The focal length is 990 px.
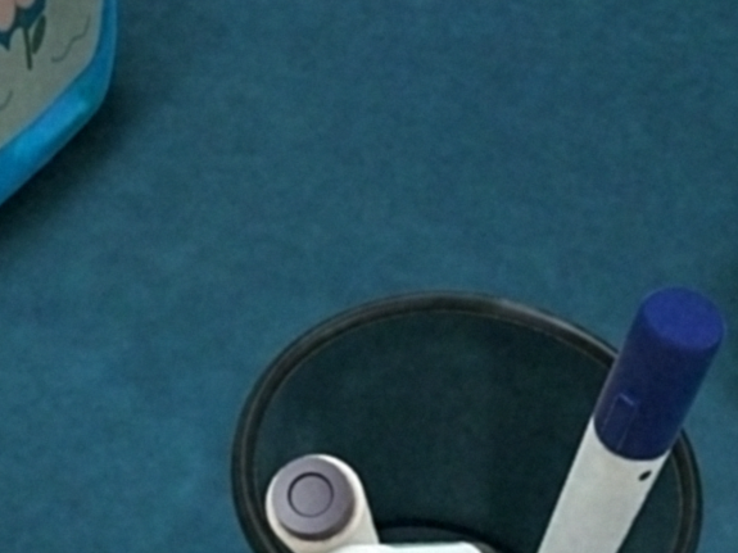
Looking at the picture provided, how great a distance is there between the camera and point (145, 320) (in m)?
0.337

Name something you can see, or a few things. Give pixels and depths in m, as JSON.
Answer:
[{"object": "white marker", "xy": [582, 539], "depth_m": 0.194}]

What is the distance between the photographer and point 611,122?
1.425 feet

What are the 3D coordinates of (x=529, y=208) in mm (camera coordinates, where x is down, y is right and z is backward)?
(-26, 63, -391)

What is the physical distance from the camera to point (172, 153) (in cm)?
39.8

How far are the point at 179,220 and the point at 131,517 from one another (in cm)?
12.4

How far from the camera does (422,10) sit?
483 mm

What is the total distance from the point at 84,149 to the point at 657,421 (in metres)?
0.287

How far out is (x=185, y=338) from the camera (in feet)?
1.092

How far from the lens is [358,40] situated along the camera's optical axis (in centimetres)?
46.1

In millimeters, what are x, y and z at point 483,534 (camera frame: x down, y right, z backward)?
(75, 33, -280)

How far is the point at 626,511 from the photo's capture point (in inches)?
7.30

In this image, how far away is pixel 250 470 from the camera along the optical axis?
18.2cm

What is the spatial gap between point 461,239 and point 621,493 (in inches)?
7.99
